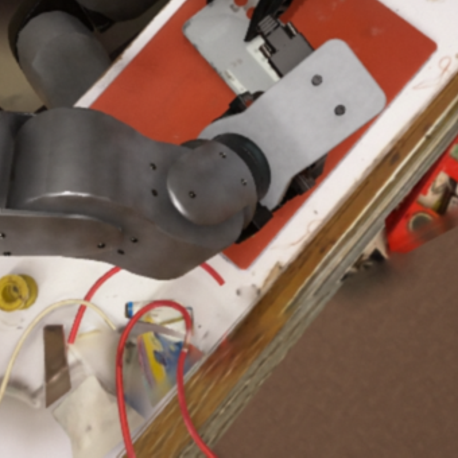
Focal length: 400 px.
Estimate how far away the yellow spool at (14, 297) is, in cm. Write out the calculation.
Actual size ≈ 3.0 cm
Endpoints: (14, 274), (14, 311)
Size in the image = 311 − 274 = 37 px
Depth = focal length × actual size / size in the image = 400 × 3.0 / 37 = 32.4 cm
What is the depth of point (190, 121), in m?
0.360
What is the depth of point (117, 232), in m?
0.165
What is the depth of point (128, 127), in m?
0.176
